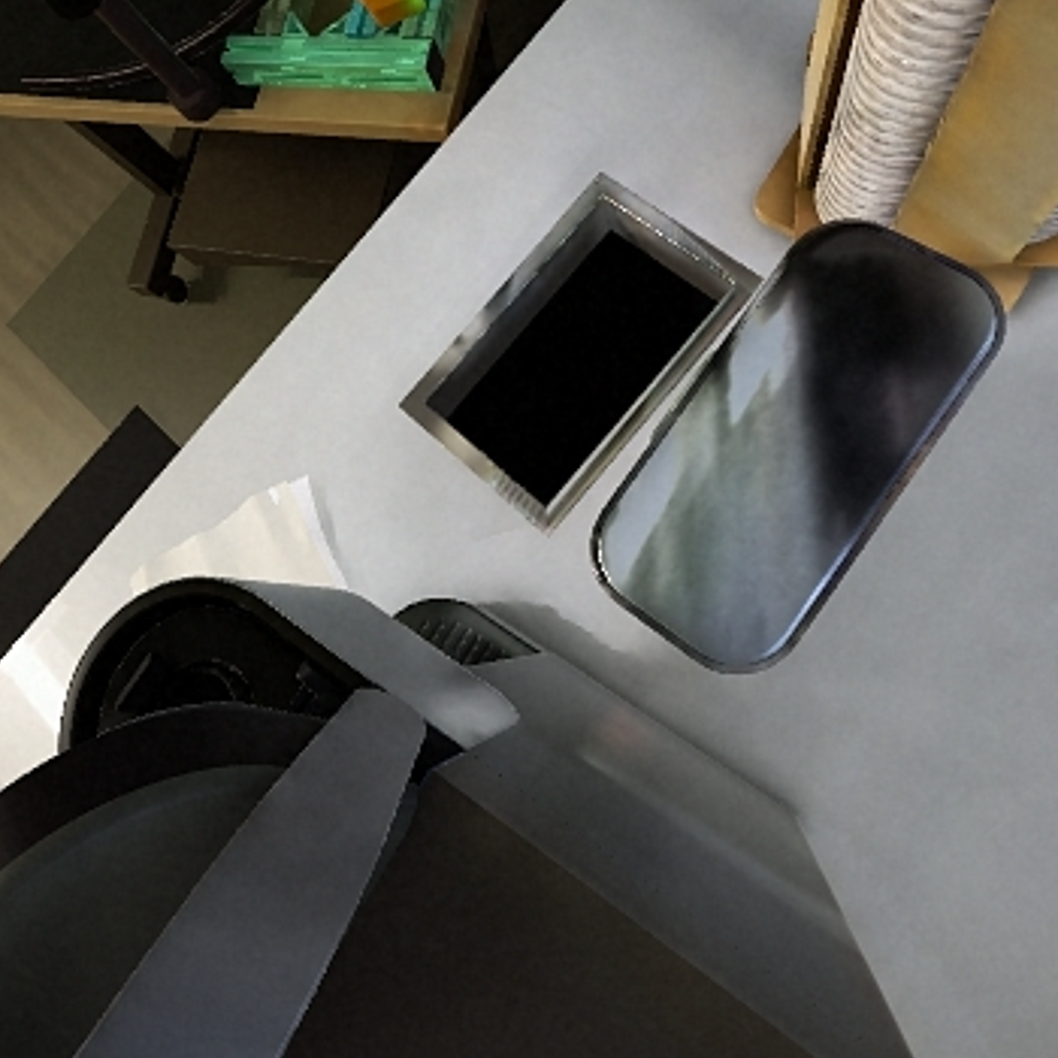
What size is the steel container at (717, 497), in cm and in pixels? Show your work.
Real size ~ 23.2 cm
Opposite edges: (659, 633), (927, 245)
Size in the image = sqrt((927 - 659)**2 + (633 - 245)**2) = 472 px
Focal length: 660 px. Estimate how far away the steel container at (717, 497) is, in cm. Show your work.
Depth = focal length * real size / size in the image = 660 * 23.2 / 472 = 32.4 cm
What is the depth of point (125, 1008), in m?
0.11
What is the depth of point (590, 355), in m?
1.00
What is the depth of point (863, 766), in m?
0.48
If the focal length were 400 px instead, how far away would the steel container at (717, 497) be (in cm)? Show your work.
Depth = focal length * real size / size in the image = 400 * 23.2 / 472 = 19.7 cm
